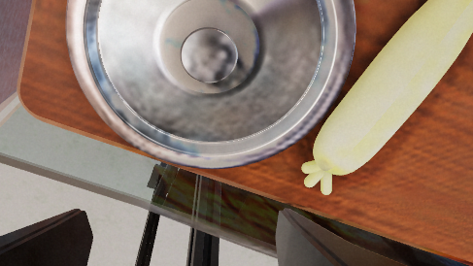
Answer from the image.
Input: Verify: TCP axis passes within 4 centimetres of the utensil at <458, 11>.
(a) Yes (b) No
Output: (b)
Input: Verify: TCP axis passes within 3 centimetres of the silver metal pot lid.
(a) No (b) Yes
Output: (b)
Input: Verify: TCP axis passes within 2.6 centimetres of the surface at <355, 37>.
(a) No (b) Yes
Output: (a)
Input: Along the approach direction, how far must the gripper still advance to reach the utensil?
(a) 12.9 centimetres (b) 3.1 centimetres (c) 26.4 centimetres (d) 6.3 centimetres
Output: (d)
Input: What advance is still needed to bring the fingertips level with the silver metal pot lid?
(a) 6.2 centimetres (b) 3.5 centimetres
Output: (a)
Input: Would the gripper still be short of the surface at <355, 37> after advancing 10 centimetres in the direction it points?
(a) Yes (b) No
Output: (b)
